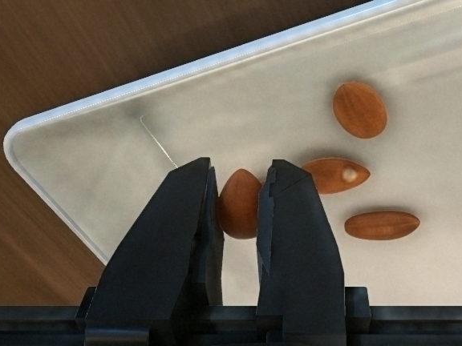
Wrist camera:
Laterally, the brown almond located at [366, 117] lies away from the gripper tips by 3.2 cm to the right.
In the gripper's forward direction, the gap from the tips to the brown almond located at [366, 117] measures 1.8 cm.
